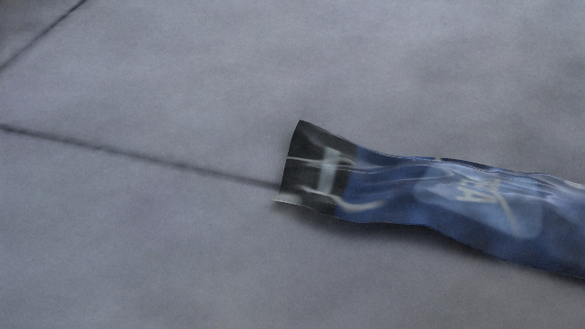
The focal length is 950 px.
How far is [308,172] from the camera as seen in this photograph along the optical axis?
23.5 centimetres

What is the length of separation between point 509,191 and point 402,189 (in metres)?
0.03

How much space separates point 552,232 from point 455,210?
22 millimetres

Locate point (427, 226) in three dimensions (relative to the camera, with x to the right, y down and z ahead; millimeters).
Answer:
(31, 14, 217)

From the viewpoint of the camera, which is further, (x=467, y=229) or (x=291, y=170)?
(x=291, y=170)

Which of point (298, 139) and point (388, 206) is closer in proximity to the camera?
point (388, 206)

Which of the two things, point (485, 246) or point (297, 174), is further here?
point (297, 174)

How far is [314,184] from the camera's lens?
0.765 ft

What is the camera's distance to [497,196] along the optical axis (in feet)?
0.72

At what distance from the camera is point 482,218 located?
0.21 m

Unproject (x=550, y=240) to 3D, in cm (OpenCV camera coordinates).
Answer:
(5.8, 1.7, 21.2)

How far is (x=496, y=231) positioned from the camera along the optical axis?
214mm

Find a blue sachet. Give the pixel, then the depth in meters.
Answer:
[539, 218], 0.215 meters

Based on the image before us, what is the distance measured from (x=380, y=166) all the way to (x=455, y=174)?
0.063 feet

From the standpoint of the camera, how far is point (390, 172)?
236 mm

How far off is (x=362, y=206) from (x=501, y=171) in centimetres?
4.5

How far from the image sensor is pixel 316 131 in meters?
0.25

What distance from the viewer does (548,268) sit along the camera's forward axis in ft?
0.69
